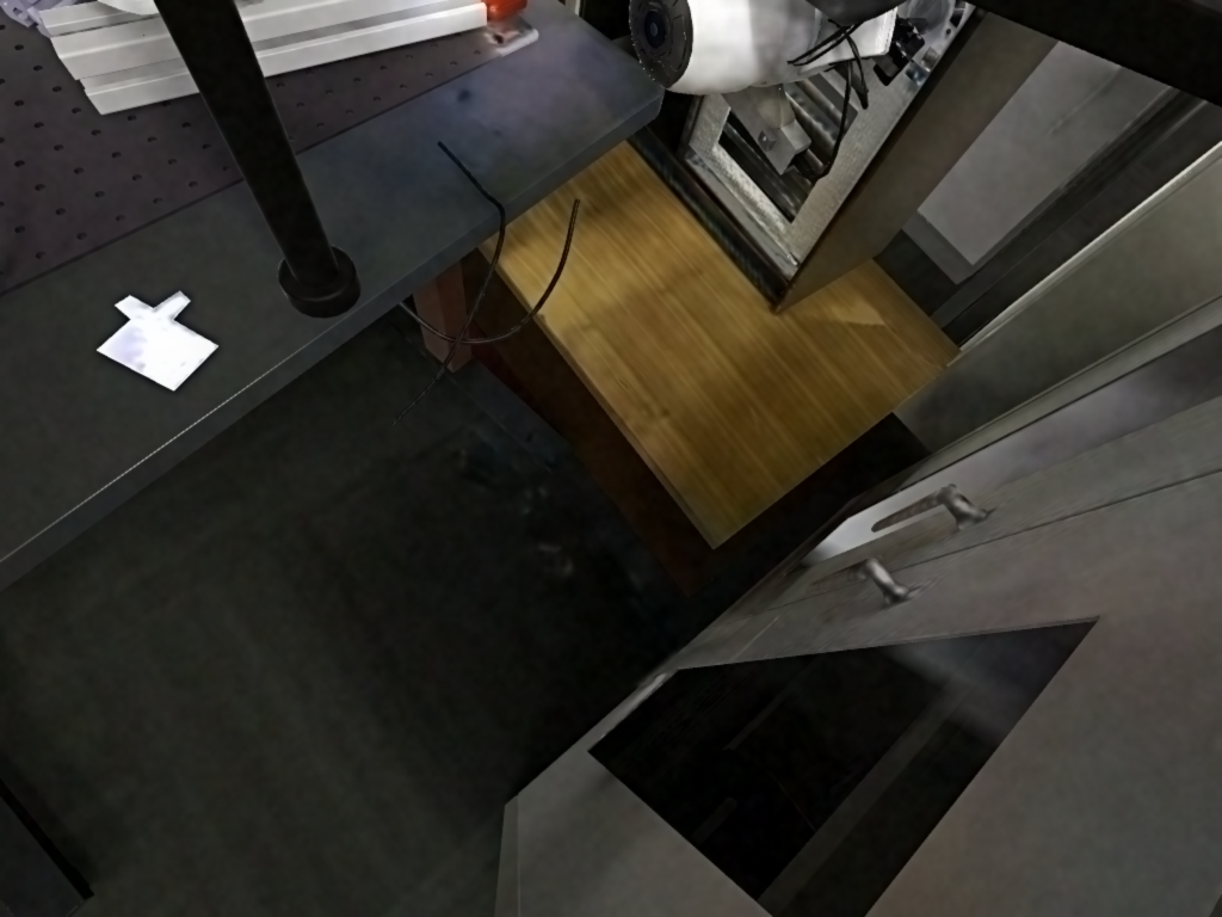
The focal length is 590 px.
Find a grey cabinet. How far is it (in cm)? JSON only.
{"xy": [1061, 438], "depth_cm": 56.6}
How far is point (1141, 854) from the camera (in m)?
0.16
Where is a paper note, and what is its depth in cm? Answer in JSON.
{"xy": [174, 354], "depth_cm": 36.7}
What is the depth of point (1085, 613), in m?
0.27
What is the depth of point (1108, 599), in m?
0.27
